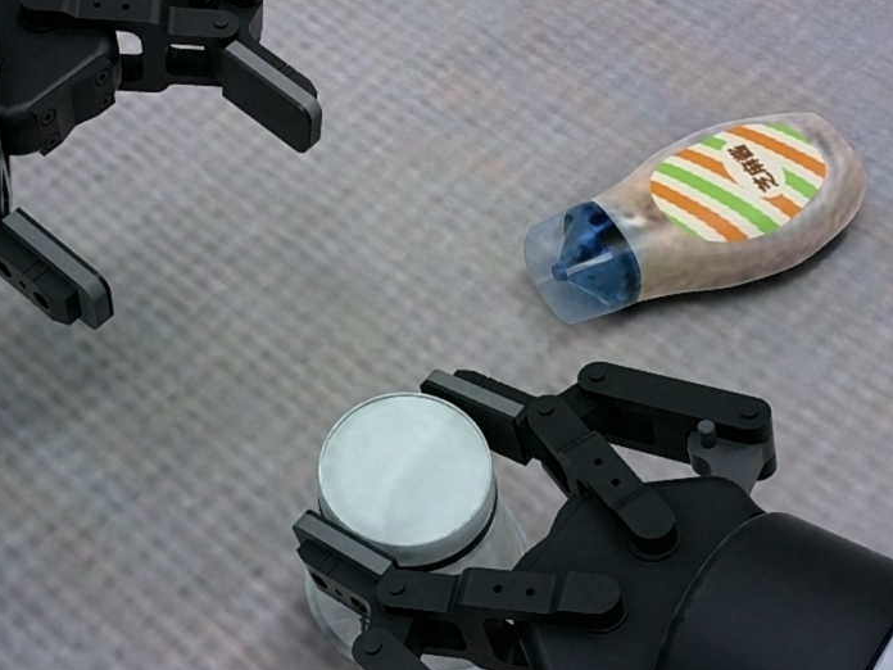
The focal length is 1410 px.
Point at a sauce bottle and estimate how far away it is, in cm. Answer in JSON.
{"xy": [729, 226], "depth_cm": 57.0}
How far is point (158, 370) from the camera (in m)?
0.576
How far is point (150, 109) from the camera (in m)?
0.664
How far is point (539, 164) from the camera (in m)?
0.641
